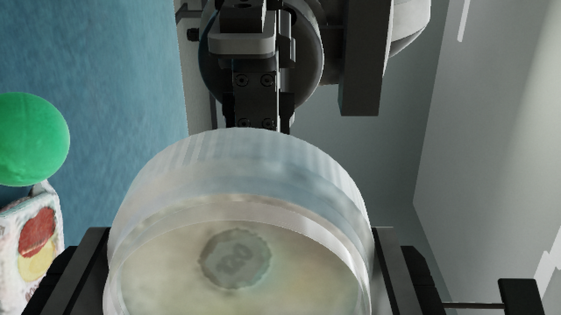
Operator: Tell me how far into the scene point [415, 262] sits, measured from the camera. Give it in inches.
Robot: 4.8
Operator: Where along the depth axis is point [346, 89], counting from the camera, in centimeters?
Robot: 30.3
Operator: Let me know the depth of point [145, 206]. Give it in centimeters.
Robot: 10.9
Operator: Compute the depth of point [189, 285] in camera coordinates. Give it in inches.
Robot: 4.6
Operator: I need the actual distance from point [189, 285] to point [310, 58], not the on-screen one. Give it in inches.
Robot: 7.1
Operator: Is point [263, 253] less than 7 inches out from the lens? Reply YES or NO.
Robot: YES
